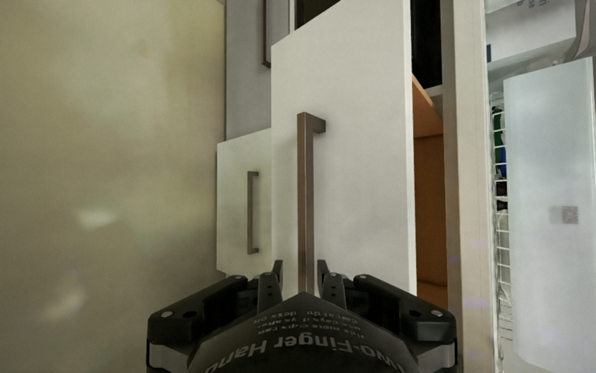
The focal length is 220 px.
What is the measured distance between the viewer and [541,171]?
41.3 centimetres

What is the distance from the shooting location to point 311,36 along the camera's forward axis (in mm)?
237

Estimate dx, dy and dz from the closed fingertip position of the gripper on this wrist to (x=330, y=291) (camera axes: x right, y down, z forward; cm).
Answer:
(1.5, -2.0, -7.8)

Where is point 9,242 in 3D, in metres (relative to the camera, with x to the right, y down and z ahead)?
(-0.685, 0.132, 0.530)

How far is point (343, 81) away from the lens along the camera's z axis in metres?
0.210

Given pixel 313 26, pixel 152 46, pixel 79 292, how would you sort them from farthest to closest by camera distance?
pixel 152 46, pixel 79 292, pixel 313 26

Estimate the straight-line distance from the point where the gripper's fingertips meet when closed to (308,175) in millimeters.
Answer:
84

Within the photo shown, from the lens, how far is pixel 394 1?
0.180 metres

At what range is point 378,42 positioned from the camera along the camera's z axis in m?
0.189

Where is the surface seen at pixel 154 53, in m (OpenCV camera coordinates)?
(-0.494, -0.458, 0.768)

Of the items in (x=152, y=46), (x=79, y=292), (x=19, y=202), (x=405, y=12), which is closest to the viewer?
(x=405, y=12)

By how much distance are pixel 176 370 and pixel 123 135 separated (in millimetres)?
821

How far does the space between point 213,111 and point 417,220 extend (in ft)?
2.786

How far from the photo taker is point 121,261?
68.7 centimetres

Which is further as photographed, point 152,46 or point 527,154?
point 152,46

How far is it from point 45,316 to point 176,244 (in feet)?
1.101

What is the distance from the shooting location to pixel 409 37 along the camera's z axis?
185 millimetres

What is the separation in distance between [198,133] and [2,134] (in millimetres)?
472

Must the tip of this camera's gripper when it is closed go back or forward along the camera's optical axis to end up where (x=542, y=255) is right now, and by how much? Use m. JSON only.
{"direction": "forward", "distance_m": 0.218}

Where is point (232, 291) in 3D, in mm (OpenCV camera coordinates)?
(-38, 61, 131)

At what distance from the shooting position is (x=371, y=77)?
19.2cm

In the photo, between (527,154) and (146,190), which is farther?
(146,190)

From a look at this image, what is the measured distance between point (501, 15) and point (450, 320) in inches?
25.25

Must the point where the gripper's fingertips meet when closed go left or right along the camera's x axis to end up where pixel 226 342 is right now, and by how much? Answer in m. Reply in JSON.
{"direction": "left", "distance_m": 0.019}

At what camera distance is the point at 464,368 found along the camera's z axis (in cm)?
33.6

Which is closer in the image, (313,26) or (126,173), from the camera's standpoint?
(313,26)

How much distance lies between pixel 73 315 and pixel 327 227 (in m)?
0.808
